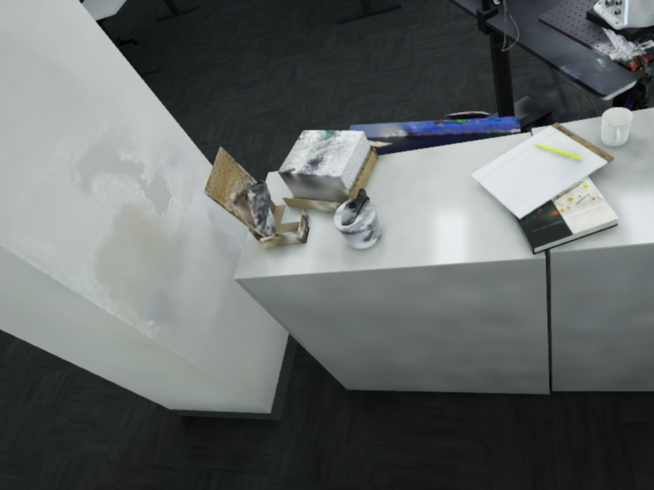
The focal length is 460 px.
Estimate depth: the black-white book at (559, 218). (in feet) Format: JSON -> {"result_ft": 3.7}
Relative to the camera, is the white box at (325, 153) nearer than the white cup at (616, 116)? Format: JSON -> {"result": false}
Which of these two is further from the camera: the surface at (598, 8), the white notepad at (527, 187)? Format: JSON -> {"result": "surface at (598, 8)"}
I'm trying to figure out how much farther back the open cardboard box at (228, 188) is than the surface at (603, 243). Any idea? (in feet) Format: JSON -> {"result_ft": 1.1}
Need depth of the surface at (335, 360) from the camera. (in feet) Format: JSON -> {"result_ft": 6.4}
